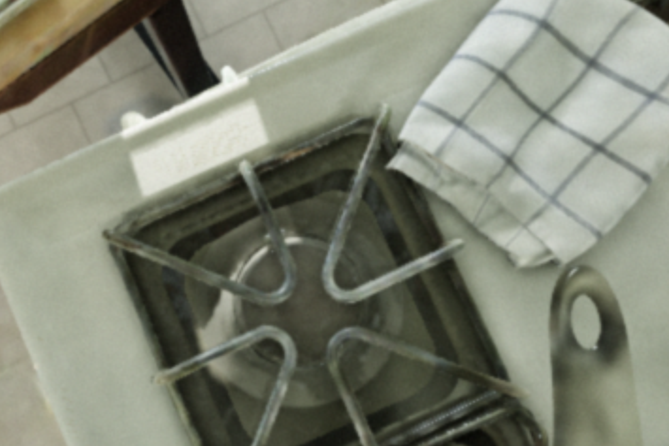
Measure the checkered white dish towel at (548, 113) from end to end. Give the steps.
Real size ≈ 14.2 cm
Edges: (461, 45), (644, 189)
Size in pixels = sqrt((644 - 461)^2 + (189 - 45)^2) = 233 px
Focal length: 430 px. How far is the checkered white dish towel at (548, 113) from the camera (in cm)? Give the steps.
Distance = focal length * real size / size in pixels = 430 * 14.2 / 233 = 26.2 cm
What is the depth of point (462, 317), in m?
0.30
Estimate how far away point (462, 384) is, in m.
0.31
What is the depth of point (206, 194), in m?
0.30
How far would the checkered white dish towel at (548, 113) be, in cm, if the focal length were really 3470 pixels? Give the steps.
Distance = focal length * real size / size in pixels = 3470 * 14.2 / 233 = 211.5 cm
